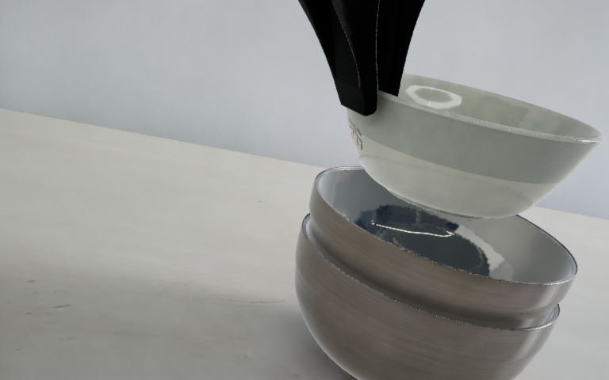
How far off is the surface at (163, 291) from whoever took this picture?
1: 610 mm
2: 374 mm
2
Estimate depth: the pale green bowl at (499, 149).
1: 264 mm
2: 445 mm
1
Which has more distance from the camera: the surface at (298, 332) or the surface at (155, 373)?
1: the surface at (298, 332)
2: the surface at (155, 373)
1
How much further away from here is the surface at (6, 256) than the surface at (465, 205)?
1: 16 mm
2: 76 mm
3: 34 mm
2
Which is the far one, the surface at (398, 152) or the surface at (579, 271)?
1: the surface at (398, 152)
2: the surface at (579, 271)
2
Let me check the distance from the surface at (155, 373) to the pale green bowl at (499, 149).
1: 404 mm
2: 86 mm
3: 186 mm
3
